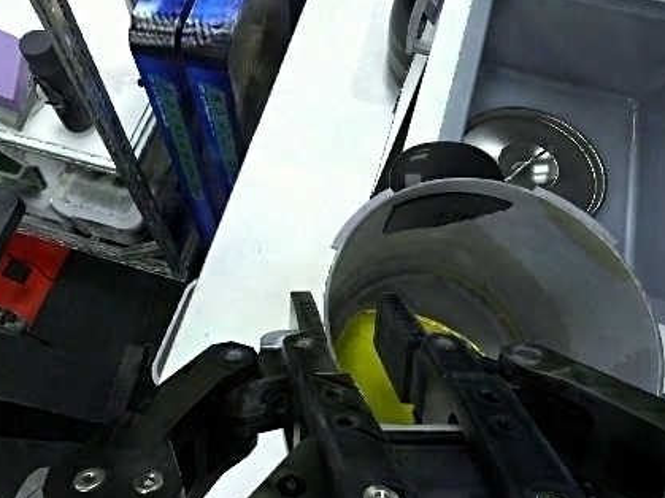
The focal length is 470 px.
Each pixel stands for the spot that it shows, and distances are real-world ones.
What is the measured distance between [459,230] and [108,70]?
118.1 centimetres

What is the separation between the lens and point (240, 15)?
2.939 ft

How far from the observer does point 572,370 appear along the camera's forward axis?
0.120m

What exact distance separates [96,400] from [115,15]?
3.960 ft

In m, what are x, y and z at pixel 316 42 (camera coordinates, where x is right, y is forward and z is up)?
(-0.047, 1.060, 0.459)

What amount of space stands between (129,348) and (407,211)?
58.28 inches

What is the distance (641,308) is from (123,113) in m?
1.144

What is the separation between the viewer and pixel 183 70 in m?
0.930

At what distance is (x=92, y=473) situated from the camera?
0.072 meters

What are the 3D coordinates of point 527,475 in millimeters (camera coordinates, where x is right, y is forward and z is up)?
(29, 78, -35)

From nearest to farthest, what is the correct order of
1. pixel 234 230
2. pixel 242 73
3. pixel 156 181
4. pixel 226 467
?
1. pixel 226 467
2. pixel 234 230
3. pixel 242 73
4. pixel 156 181

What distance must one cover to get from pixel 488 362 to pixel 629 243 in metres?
0.313

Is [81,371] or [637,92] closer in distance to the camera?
[637,92]

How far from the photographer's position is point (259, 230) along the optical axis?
2.801ft

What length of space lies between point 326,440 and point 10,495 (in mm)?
1781

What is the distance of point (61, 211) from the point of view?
54.11 inches

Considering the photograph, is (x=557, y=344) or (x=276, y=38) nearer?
(x=557, y=344)

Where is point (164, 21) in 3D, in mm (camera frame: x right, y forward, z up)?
(-324, 854, 430)

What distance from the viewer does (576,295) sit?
0.739 feet

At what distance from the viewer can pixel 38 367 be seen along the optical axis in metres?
1.488

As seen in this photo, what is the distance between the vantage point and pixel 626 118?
1.455 ft

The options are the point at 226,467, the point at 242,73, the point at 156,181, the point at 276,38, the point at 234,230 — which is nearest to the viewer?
the point at 226,467

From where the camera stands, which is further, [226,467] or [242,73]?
[242,73]
